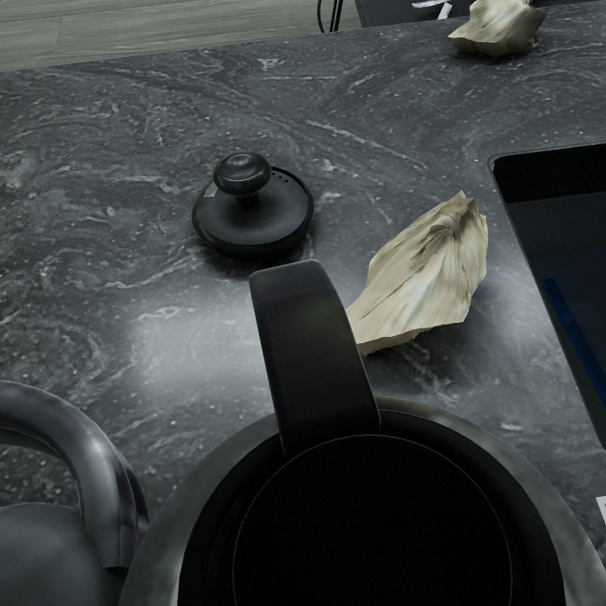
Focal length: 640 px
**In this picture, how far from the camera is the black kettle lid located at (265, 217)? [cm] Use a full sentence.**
Along the camera's viewing axis, the black kettle lid located at (265, 217) is 40.1 cm out.

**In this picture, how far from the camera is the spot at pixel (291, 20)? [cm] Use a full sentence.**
Along the camera's viewing axis, the spot at pixel (291, 20) is 215.6 cm out.

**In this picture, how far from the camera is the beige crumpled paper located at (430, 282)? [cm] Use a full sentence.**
Along the camera's viewing axis, the beige crumpled paper located at (430, 282) is 33.4 cm out.

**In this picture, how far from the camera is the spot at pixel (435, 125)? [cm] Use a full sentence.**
Along the camera's viewing axis, the spot at pixel (435, 125) is 47.4 cm out.

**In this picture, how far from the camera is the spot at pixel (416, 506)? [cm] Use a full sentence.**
Along the camera's viewing axis, the spot at pixel (416, 506) is 13.2 cm out.

